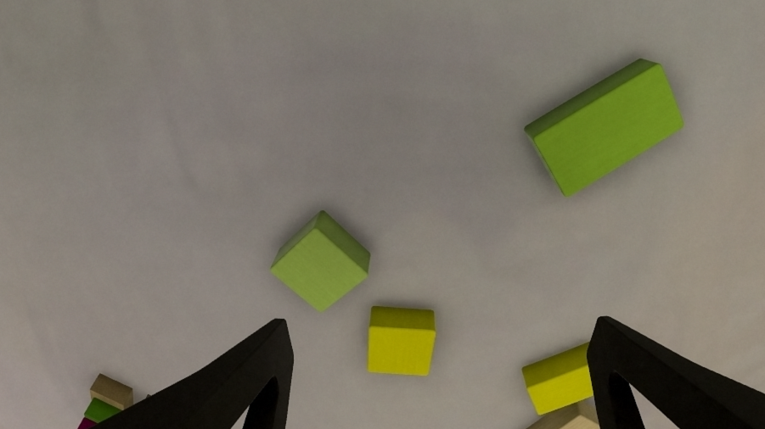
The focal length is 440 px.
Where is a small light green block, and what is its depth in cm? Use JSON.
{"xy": [324, 271], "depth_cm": 16.4}
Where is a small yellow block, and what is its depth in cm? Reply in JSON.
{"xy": [406, 330], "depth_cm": 18.1}
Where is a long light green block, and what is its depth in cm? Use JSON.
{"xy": [576, 143], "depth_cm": 13.9}
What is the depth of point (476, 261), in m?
0.181
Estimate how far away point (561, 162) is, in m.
0.143
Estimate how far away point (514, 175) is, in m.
0.161
